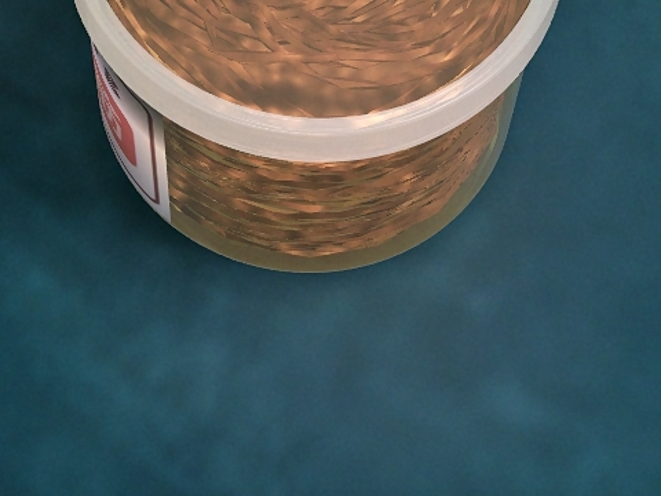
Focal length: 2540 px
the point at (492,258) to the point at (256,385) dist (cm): 5.0
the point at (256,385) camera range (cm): 45.9
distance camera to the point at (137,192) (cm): 47.3
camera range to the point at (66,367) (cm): 45.9
